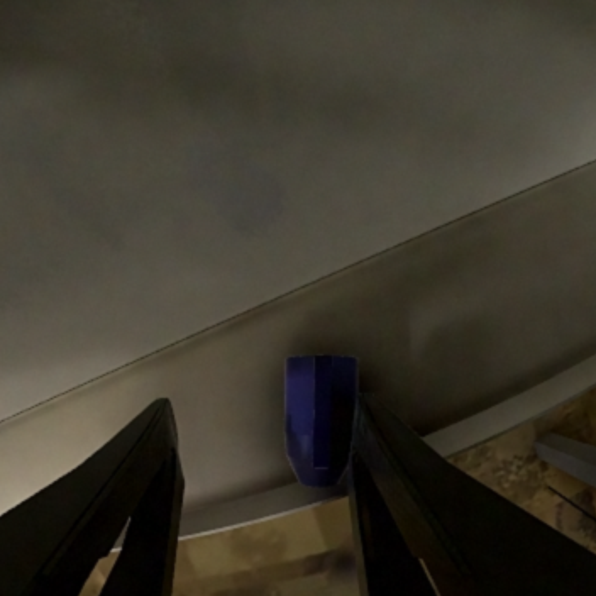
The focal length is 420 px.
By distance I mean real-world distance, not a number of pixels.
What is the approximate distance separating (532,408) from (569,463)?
0.686 m

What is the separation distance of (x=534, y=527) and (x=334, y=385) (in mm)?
62

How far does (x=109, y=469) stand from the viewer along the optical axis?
0.060 m

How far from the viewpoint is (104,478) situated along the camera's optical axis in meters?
0.057

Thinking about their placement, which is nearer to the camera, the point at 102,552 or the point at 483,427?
the point at 102,552

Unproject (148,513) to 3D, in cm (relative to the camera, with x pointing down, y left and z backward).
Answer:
(4.7, 3.2, -7.9)

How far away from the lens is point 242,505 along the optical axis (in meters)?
0.114

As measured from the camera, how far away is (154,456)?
0.248 feet

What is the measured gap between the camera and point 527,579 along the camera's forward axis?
0.035 metres

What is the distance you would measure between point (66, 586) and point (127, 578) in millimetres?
37

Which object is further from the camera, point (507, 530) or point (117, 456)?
point (117, 456)

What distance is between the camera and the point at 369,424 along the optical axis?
0.080m

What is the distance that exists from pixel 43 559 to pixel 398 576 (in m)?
0.068

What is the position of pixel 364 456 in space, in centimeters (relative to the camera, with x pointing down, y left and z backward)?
(3.1, -1.4, -8.0)

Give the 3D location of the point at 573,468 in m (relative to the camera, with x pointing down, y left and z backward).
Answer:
(0.277, -0.475, -0.578)

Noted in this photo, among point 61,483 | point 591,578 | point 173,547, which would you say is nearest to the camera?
point 591,578

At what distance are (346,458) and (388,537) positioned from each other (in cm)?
2.5

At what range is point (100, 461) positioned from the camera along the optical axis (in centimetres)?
6.2

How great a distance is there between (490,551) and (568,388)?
0.076 m

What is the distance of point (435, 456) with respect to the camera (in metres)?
0.066

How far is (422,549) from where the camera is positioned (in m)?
0.049

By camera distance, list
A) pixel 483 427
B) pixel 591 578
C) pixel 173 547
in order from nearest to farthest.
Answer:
pixel 591 578
pixel 173 547
pixel 483 427

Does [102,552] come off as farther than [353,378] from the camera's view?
No
